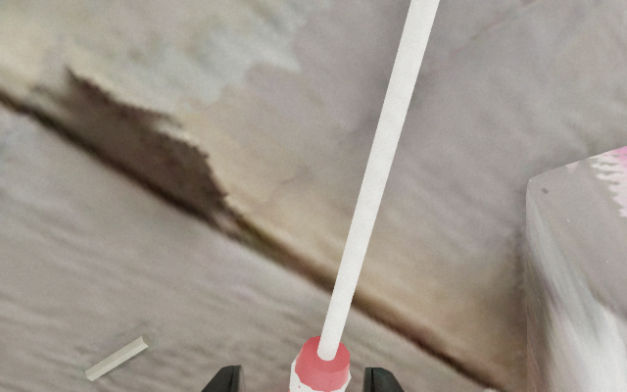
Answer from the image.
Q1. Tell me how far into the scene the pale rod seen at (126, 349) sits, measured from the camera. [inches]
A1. Maybe 4 inches.

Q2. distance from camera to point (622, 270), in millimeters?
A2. Roughly 86 millimeters from the viewpoint.

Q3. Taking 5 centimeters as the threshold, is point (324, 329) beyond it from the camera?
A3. yep

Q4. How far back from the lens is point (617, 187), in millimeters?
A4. Depth: 102 millimeters.

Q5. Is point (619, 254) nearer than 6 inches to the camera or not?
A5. yep

